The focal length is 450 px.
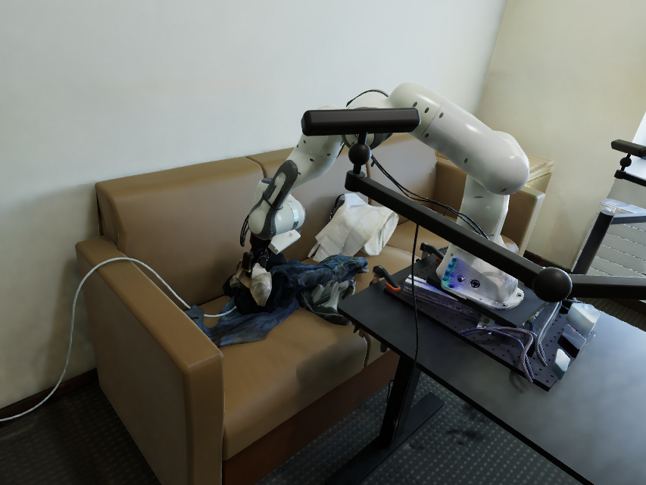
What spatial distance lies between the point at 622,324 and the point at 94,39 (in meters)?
1.67

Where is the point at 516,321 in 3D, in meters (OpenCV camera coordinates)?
(0.462, 0.189, 1.111)

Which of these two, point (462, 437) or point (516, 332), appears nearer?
point (516, 332)

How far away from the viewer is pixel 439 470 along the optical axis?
162.9 centimetres

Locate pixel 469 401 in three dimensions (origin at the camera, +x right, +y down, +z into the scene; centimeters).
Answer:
(30.8, 33.4, 97.3)

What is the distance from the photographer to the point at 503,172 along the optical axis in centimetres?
99.1

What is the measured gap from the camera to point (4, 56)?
44.62 inches

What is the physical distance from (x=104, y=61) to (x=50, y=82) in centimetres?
16.3

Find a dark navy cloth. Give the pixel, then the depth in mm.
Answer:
(277, 293), 1518 mm

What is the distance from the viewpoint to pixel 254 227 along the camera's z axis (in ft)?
4.19

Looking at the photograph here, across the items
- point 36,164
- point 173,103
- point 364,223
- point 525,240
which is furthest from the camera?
point 525,240

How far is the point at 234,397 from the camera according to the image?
1262mm

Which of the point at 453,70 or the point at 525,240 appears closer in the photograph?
the point at 525,240

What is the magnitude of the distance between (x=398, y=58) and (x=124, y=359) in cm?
184.3

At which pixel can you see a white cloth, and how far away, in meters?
(359, 224), 1.874 meters

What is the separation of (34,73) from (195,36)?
0.51 meters

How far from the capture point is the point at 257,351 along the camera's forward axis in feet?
4.54

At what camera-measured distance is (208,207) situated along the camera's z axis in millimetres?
1571

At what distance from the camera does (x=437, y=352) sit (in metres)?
1.08
